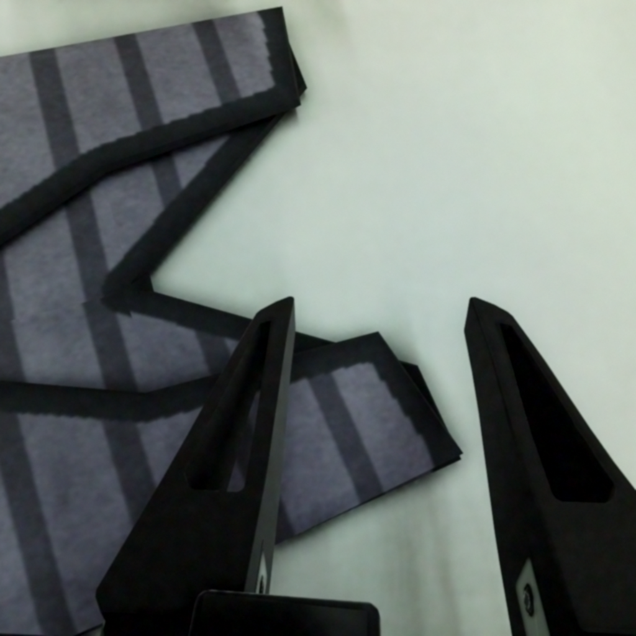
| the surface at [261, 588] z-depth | 8 cm |
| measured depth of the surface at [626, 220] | 20 cm |
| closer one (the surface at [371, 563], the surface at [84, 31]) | the surface at [371, 563] |
